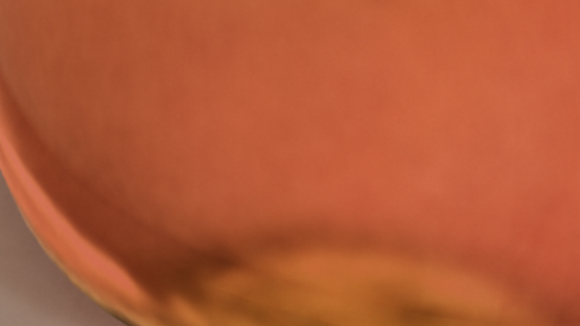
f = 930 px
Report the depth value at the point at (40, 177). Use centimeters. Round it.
I'd say 8 centimeters.

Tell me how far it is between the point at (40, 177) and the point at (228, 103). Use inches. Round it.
Somewhere around 1 inch.

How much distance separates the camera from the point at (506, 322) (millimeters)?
I'd estimate 71 millimeters.

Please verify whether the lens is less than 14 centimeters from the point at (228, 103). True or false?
true

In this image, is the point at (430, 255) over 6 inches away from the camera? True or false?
false

